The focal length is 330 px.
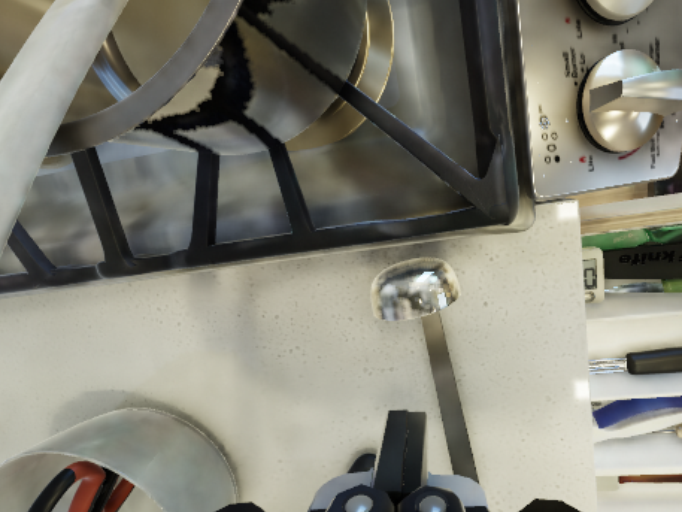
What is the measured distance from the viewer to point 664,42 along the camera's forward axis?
0.149 metres

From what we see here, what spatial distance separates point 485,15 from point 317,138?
0.147 m

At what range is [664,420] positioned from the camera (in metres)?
0.293

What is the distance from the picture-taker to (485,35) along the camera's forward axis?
15.2 centimetres

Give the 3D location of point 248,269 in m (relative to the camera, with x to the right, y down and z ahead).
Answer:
(-0.060, 0.010, 0.285)

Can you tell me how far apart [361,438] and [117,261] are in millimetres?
217

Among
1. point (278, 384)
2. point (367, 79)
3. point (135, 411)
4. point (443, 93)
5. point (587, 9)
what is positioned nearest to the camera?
point (587, 9)

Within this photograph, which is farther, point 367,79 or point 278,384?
point 278,384

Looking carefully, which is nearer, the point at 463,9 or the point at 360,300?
the point at 463,9

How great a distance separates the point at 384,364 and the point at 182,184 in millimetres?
218

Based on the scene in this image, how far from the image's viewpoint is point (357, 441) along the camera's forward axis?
0.932 feet

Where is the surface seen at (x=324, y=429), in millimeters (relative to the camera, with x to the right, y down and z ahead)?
(-3, 145, 293)

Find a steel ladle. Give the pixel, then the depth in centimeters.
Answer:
[421, 288], 17.8 centimeters

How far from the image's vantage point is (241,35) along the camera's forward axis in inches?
4.20

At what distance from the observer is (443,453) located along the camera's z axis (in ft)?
0.845

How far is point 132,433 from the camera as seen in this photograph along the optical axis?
30.2 cm

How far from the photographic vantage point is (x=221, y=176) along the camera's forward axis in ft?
0.984

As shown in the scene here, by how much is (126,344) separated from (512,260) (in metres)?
0.328

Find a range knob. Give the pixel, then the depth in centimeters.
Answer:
[636,91], 12.3 centimeters
